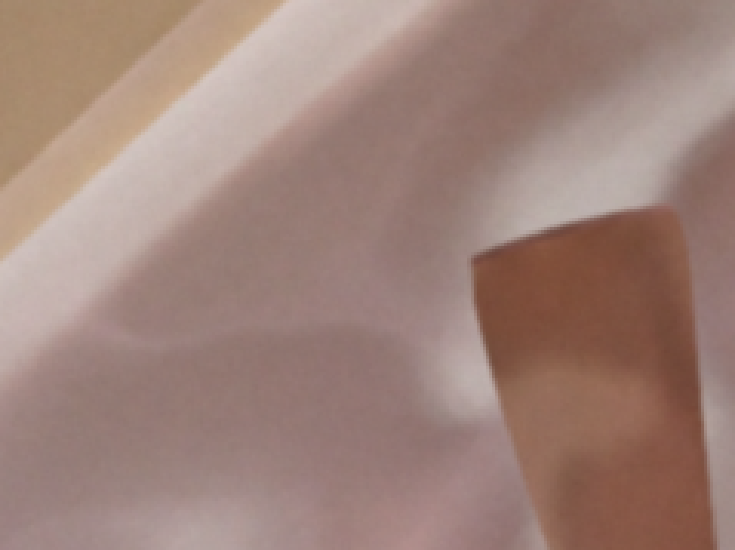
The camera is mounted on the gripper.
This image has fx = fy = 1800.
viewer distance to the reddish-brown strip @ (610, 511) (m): 0.163
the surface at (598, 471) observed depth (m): 0.160
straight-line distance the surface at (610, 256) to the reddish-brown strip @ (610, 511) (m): 0.028
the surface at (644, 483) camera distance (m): 0.161
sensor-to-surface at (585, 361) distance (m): 0.153
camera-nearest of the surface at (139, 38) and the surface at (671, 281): surface at (139, 38)
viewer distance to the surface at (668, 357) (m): 0.153
